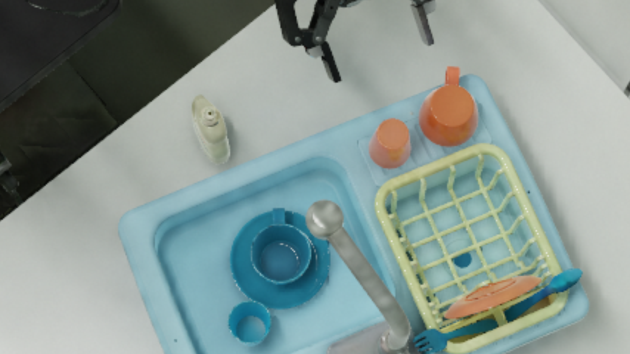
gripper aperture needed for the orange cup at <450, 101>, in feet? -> 0.2 ft.
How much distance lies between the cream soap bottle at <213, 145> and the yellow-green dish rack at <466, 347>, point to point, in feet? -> 1.1 ft.
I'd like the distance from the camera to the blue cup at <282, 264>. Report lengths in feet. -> 5.5 ft.
